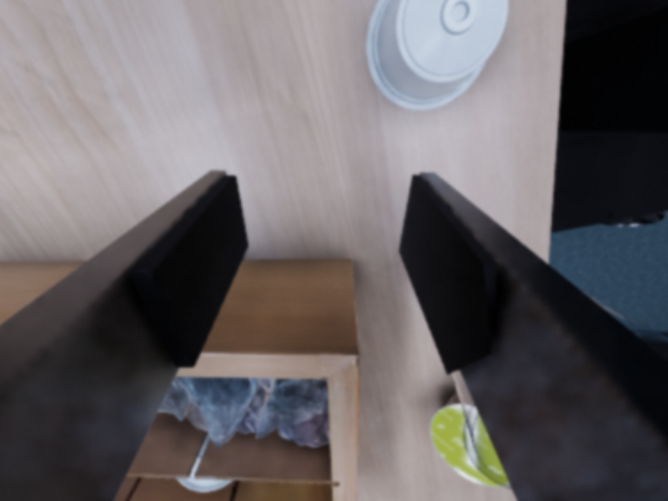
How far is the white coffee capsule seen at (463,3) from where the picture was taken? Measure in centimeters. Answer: 8.4
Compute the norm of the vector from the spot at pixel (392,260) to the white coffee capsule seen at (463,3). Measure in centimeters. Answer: 11.7
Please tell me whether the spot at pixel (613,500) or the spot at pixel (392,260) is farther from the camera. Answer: spot at pixel (392,260)
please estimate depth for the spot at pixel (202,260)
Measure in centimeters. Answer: 5.2
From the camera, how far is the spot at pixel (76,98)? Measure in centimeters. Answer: 12.8
